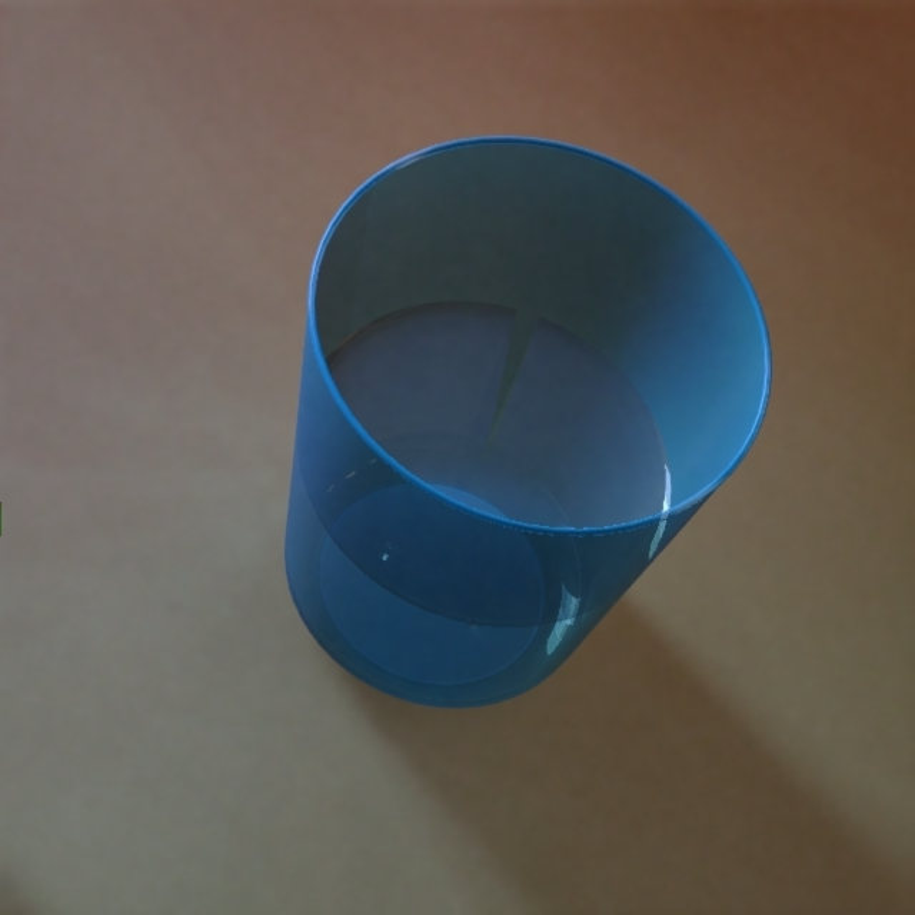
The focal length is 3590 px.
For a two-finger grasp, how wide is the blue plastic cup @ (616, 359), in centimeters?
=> 7.5 cm
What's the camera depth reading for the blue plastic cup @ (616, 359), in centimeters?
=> 63.1 cm
